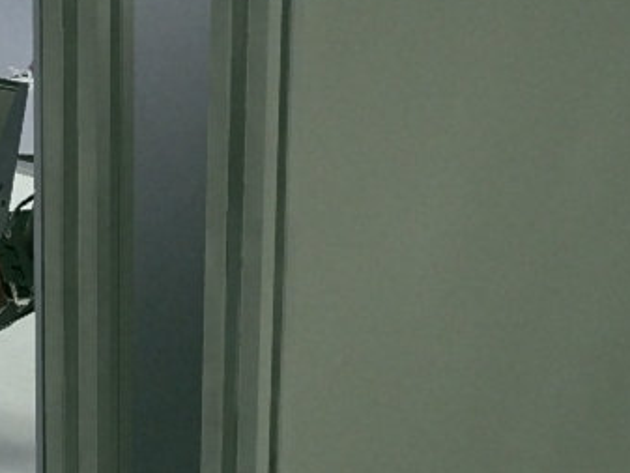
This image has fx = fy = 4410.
From the viewpoint of this photo, the spot at pixel (x=356, y=279) is 2.7 m away.
From the look of it, the spot at pixel (x=116, y=15) is 2.6 m from the camera.
The spot at pixel (x=372, y=401) sits 2.8 m from the camera.
The spot at pixel (x=535, y=118) appears at a camera distance of 2.9 m.
The estimated depth of the spot at pixel (x=223, y=331) from the camera is 2.6 m.
The spot at pixel (x=535, y=118) lies at a distance from the spot at pixel (x=356, y=279) of about 0.2 m.
